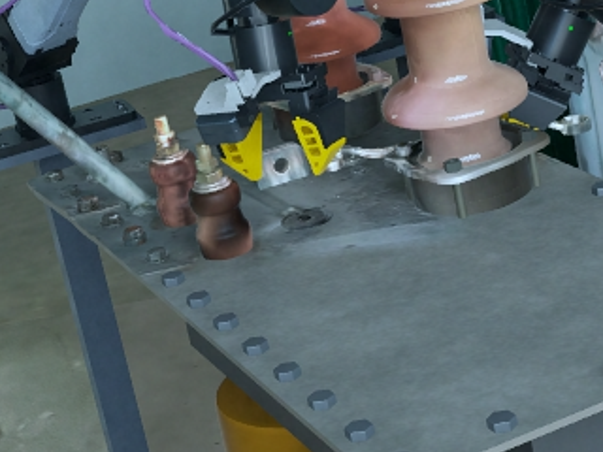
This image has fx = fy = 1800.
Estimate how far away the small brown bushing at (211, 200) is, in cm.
158.8
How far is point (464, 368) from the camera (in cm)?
132.7
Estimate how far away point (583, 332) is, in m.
1.349
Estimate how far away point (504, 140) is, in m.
1.649
